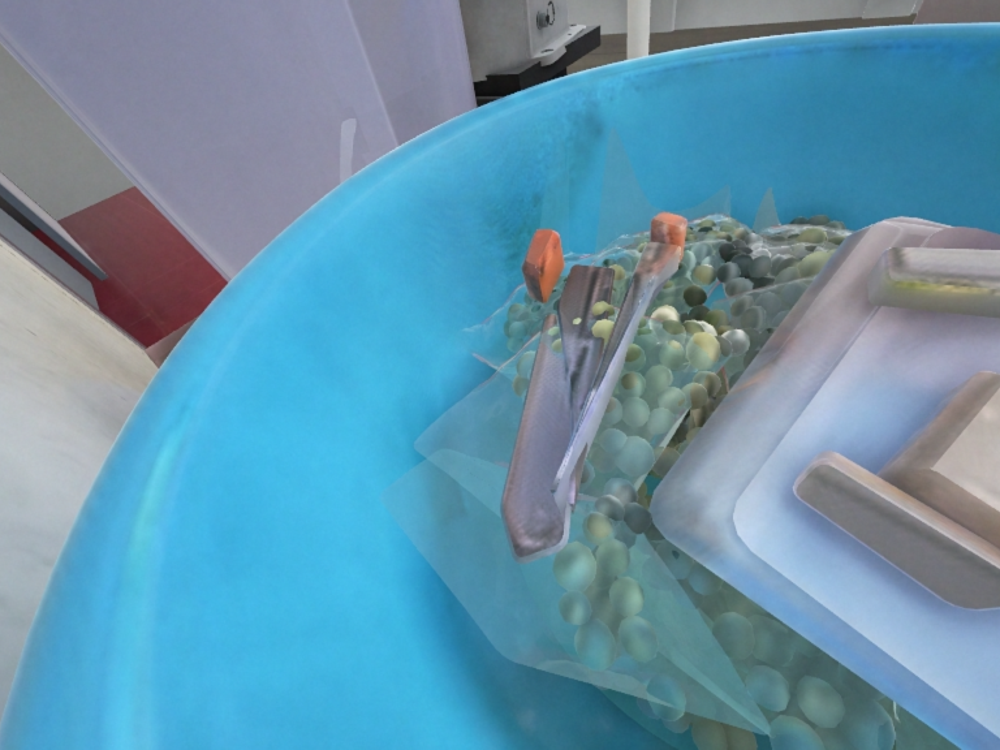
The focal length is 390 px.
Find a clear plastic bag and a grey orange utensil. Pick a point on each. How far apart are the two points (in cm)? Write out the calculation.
Clear plastic bag: at (647, 624), depth ≈ 6.1 cm
Grey orange utensil: at (534, 488), depth ≈ 7.6 cm
Gap in the image plane ≈ 2.4 cm
Depth gap = 7.6 - 6.1 = 1.5 cm
Total distance = √(gap in the image plane² + depth gap²) = √(2.4² + 1.5²) = 2.8 cm
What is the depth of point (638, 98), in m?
0.14
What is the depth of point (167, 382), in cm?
6.6
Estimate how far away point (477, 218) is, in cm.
14.3
